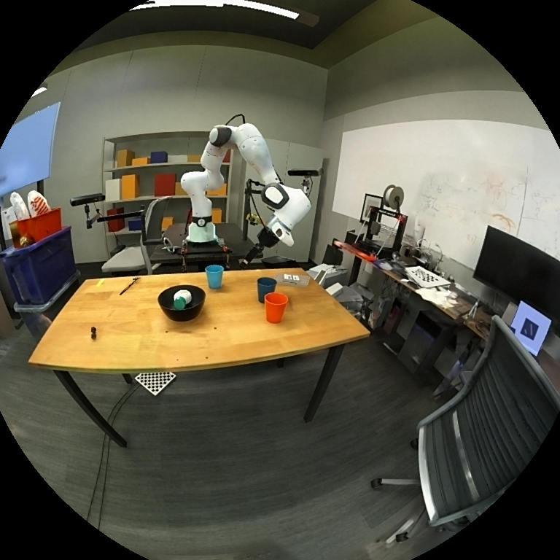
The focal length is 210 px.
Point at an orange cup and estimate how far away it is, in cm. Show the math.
Location: (277, 308)
Endpoints: (276, 292), (276, 323)
Apparent size = 323 − 292 = 31 px
Physical size ≈ 10.7 cm
Depth = focal length × physical size / apparent size = 210 × 10.7 / 31 = 72.5 cm
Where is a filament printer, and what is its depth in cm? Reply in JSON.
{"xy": [373, 246], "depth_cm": 164.0}
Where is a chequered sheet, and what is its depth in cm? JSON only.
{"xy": [439, 283], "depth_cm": 107.9}
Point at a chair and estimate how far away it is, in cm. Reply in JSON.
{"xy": [454, 430], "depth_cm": 43.5}
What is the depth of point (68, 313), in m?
0.538
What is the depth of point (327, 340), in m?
0.658
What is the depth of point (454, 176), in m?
1.173
